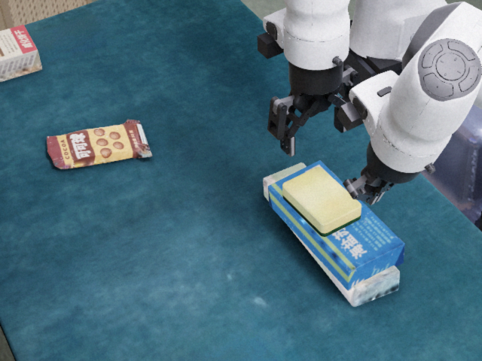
Query: dist the yellow sponge @ 329,213 to the cocoa snack packet @ 109,139, in feet? Answer in a sentence.
Result: The yellow sponge @ 329,213 and the cocoa snack packet @ 109,139 are 1.5 feet apart.
Query: Could you tell me whether the yellow sponge would fit into a gap 0.4 feet wide?
Result: Yep
Query: What's the real length of the yellow sponge, longest dimension, in feet? Answer in a sentence.
Result: Taking its longest dimension, the yellow sponge measures about 0.4 feet.
Query: Okay, the cocoa snack packet @ 109,139 versus the blue box @ 376,249: which one's closer to the camera? Answer in a sentence.
Result: Comparing the cocoa snack packet @ 109,139 and the blue box @ 376,249, the smaller distance from the camera belongs to the blue box.
